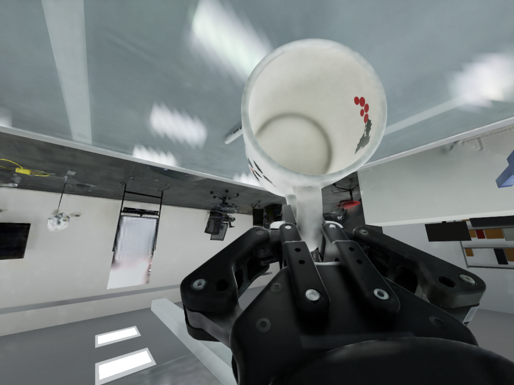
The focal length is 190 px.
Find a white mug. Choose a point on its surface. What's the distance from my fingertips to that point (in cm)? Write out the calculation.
Where the fingertips would meet: pixel (298, 214), depth ≈ 17.0 cm
White mug: pixel (306, 99), depth ≈ 18.0 cm
Ahead = object depth − fingertip depth = 18.0 − 17.0 = 1.0 cm
Right of the fingertips ≈ 1.0 cm
Down from the fingertips ≈ -10.8 cm
Distance = √(ahead² + right² + down²) = √(1.0² + 1.0² + (-10.8)²) = 10.9 cm
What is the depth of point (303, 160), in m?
0.211
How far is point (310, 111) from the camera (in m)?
0.199
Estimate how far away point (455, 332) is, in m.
0.063
